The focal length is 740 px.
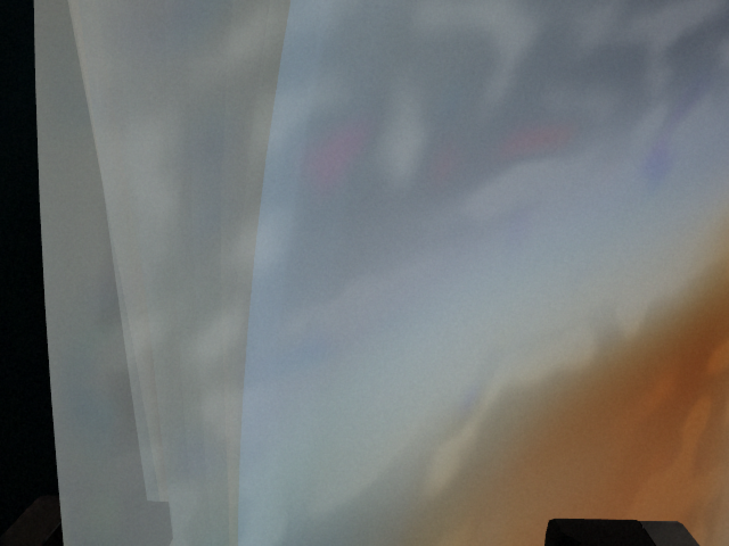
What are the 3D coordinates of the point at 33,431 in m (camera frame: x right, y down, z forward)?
(-0.046, 0.022, 0.102)

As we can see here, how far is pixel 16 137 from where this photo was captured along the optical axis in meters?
0.090

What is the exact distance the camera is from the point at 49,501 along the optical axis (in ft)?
0.274

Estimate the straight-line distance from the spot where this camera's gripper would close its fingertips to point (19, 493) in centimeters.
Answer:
5.0

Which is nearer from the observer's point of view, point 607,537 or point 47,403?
point 607,537

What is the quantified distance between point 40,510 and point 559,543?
0.057 m

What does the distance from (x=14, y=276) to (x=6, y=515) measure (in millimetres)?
35

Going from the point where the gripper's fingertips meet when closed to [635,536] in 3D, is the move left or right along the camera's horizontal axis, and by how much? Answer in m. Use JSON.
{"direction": "right", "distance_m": 0.030}

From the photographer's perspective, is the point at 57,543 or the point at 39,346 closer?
the point at 57,543

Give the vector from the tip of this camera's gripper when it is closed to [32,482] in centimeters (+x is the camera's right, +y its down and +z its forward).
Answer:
(-4.6, -0.5, 1.4)

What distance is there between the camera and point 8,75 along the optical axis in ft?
0.285

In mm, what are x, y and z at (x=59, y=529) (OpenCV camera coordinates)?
(-32, 27, 78)

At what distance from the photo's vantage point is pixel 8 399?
9.9 cm

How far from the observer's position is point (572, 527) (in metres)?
0.082

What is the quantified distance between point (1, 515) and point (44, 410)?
0.65 inches

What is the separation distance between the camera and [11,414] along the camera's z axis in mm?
100

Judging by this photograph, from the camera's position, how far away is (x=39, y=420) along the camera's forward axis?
10.2cm

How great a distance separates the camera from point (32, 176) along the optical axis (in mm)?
92

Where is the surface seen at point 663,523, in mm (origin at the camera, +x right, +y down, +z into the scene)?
(34, 28, 83)

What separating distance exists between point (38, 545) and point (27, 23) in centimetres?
5.8

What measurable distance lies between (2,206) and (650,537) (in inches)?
3.33

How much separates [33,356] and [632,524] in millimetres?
78

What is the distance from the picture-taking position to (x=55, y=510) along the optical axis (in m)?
0.082
